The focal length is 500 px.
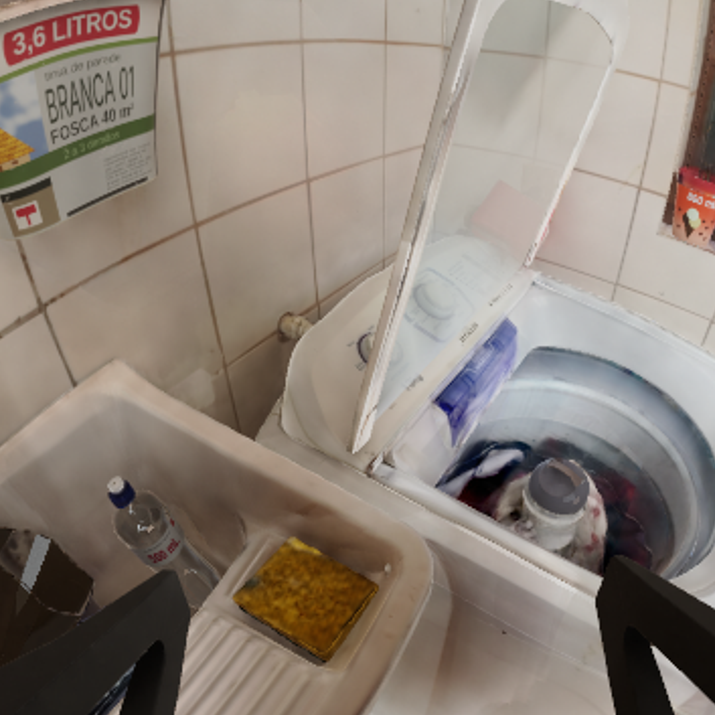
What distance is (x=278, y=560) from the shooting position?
391 millimetres

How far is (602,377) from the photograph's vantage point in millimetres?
911

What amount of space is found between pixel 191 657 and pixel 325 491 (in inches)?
7.13

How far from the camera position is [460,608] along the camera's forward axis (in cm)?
50.6

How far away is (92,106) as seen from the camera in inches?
10.36

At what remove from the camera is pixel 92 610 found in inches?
18.42

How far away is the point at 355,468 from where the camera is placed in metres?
0.53

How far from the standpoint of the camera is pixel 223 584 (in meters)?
0.41

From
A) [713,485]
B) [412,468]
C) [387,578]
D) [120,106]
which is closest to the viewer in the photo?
[120,106]

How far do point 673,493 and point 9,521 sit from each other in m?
1.00

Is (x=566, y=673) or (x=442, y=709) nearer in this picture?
(x=566, y=673)

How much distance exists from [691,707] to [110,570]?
72.7cm

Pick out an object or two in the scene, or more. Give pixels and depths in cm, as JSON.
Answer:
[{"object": "hanging white paint bucket", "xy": [13, 86], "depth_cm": 21.1}, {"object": "washing machine lid", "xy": [521, 100], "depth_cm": 40.0}]

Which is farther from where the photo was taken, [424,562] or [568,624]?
[568,624]

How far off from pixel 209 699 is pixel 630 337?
34.60 inches

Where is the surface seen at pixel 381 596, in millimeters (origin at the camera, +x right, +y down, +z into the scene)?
(17, 177, 340)

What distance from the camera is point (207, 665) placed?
32.2 cm

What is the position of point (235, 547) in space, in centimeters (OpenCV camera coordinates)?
(-13.9, 20.9, 51.7)
